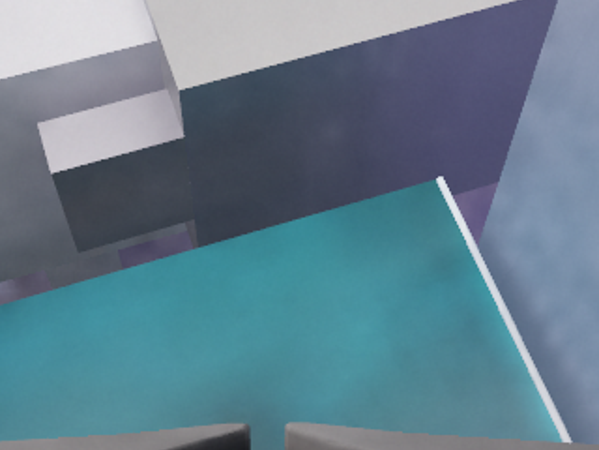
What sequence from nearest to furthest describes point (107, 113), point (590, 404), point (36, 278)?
point (590, 404) < point (107, 113) < point (36, 278)

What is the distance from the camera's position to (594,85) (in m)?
0.126

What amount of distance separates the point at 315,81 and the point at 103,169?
0.128 feet

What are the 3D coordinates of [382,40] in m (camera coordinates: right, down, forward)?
(0.014, -0.031, 0.173)

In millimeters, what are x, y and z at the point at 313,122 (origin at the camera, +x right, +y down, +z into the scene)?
(3, -18, 187)

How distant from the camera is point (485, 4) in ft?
0.577

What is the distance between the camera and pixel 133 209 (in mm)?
192

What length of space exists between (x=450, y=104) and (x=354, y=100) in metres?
0.023

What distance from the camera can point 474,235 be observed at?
323 mm

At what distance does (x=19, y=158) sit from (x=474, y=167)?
3.75 inches

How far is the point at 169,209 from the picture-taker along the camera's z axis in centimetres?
19.6

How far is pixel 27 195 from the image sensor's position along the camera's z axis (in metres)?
0.202

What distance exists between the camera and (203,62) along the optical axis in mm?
168

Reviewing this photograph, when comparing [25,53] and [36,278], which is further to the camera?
[36,278]

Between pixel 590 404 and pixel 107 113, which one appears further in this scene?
pixel 107 113

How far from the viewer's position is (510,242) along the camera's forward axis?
0.551 feet

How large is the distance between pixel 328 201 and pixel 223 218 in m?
0.023

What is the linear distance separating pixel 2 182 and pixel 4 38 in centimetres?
3.2

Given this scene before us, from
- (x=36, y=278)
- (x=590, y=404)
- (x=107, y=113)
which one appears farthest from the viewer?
(x=36, y=278)

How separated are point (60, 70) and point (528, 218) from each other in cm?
8.0

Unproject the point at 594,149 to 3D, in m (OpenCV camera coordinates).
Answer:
(0.037, -0.009, 0.131)

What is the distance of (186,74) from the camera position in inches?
6.58
